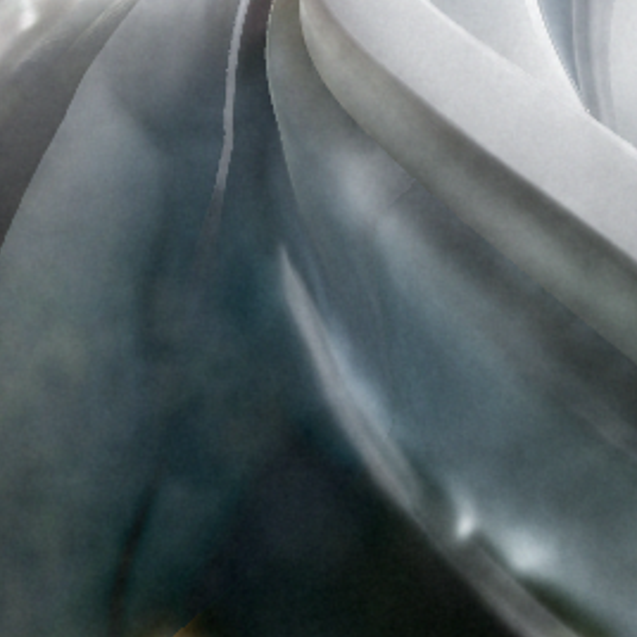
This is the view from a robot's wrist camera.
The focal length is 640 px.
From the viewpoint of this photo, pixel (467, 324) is 66 mm away.
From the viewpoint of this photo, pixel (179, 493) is 107 mm away.
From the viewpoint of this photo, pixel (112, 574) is 102 mm away.
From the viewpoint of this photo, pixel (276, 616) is 106 mm away.
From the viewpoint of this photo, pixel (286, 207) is 107 mm away.
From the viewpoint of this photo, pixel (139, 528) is 105 mm away.
